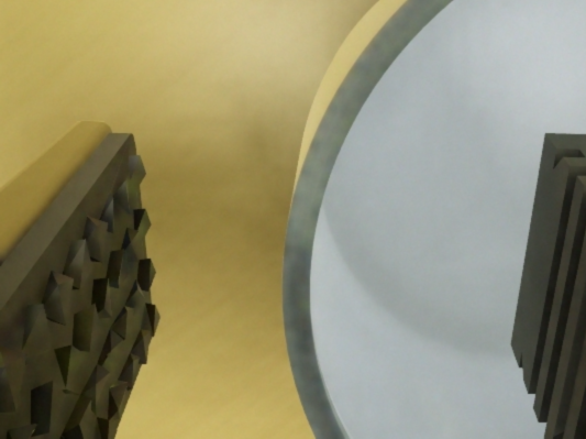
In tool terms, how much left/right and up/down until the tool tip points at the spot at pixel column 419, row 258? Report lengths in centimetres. 1.7 cm to the right; 4.6 cm down.
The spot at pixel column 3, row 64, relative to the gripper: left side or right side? Left.
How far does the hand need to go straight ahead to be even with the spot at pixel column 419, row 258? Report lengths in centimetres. Roughly 7.7 cm.
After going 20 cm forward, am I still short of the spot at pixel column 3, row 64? No.
